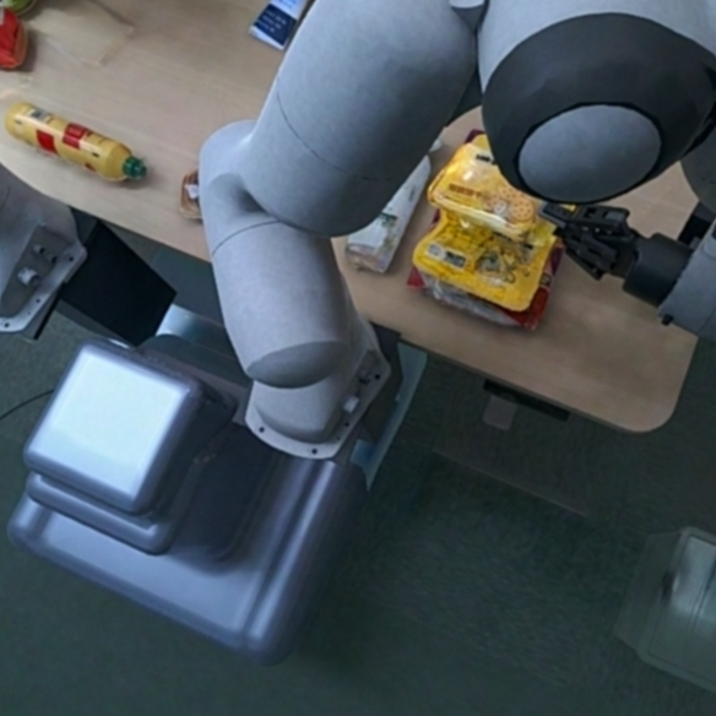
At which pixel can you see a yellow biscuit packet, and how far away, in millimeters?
(471, 168), 787 millimeters

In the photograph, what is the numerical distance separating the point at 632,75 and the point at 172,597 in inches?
46.47

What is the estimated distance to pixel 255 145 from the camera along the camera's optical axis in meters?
0.46

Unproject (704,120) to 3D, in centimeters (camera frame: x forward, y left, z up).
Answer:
(31.9, -17.4, 11.9)

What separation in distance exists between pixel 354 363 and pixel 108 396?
0.36m

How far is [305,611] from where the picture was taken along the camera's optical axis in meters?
1.20

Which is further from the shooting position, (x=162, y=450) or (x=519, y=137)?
(x=162, y=450)

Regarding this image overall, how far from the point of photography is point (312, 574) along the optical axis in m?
1.19

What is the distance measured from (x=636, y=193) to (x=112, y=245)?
83.2 centimetres

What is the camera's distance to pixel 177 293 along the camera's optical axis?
1.35 m

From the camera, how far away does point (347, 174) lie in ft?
1.36

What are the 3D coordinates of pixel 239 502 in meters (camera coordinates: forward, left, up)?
(1.177, 0.213, -0.261)

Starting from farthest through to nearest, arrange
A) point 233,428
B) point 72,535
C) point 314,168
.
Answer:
1. point 72,535
2. point 233,428
3. point 314,168

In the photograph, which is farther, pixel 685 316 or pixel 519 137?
pixel 685 316

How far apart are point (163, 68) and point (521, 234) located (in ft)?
2.27

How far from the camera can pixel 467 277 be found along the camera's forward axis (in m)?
0.85

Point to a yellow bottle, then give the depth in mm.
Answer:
(97, 157), 989 mm

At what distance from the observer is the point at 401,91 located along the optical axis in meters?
0.36

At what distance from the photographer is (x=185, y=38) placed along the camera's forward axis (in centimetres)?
109.5
